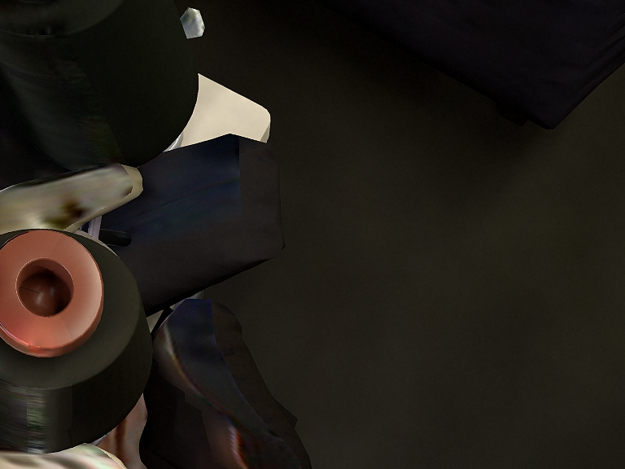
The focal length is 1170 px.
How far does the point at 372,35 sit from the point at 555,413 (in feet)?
1.994

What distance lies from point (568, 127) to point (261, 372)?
578mm

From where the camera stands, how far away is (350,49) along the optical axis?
1727mm

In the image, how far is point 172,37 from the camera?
52.2 centimetres

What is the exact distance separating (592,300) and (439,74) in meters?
0.396

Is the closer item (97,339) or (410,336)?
(97,339)

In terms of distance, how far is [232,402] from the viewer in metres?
0.751

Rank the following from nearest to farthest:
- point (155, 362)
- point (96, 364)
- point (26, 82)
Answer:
point (96, 364), point (26, 82), point (155, 362)

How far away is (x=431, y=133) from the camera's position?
5.587ft

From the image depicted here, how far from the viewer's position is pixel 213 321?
0.742 m

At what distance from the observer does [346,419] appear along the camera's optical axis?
5.212 feet

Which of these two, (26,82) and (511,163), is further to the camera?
(511,163)

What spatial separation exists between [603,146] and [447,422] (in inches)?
18.59

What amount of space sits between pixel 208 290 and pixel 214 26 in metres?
0.397

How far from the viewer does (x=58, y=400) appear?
0.436 metres

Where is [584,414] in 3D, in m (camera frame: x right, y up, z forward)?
(0.376, -0.249, 1.614)

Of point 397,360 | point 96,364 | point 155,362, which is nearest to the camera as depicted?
point 96,364

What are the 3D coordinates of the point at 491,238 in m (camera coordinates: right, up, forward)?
(0.256, -0.005, 1.669)

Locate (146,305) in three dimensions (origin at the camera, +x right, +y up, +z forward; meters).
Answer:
(-0.111, -0.047, 0.778)

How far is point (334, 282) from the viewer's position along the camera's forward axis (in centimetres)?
163.6

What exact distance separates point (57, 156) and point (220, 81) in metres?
1.144

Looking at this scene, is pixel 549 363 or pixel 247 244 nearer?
pixel 247 244

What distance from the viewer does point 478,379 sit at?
161.6 cm
